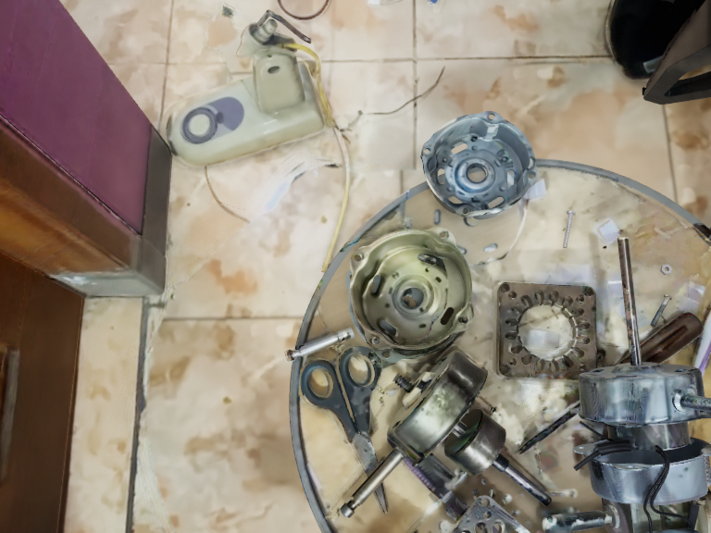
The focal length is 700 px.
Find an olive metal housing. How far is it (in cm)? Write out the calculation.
Position in the image: (420, 323)
Edges: (350, 295), (472, 284)
Apparent span = √((472 − 350)² + (295 − 284)²) = 122 px
Actual span ≈ 9.0 cm
Depth = focal length × actual span ÷ apparent span = 700 × 9.0 ÷ 122 = 51.6 cm
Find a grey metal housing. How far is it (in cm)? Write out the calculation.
Position in the image: (487, 142)
Edges: (439, 203), (516, 126)
Apparent span = √((516 − 439)² + (203 − 126)²) = 109 px
Actual span ≈ 9.2 cm
Depth = focal length × actual span ÷ apparent span = 700 × 9.2 ÷ 109 = 59.1 cm
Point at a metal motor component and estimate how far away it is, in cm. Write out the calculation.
Position in the image: (419, 415)
Edges: (343, 515), (471, 360)
Apparent span = √((471 − 343)² + (515 − 360)²) = 201 px
Actual span ≈ 14.2 cm
Depth = focal length × actual span ÷ apparent span = 700 × 14.2 ÷ 201 = 49.5 cm
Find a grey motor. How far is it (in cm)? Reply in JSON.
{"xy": [644, 408], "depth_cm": 44.6}
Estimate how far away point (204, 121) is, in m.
1.076
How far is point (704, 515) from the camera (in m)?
0.466
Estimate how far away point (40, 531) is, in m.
0.933
